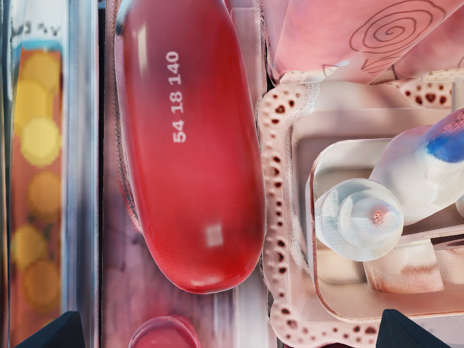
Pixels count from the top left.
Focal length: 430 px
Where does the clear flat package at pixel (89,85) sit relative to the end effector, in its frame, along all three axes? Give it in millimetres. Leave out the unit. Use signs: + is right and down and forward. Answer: (-72, -34, 129)
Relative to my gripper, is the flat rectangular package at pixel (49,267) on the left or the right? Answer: left
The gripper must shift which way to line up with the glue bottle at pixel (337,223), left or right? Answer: right
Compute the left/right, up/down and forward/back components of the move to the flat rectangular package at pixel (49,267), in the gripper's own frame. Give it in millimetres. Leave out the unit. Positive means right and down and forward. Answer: (-82, 36, 72)
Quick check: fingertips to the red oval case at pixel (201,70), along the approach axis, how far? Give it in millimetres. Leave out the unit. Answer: 129
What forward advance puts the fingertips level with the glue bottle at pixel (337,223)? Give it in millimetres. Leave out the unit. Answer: 66
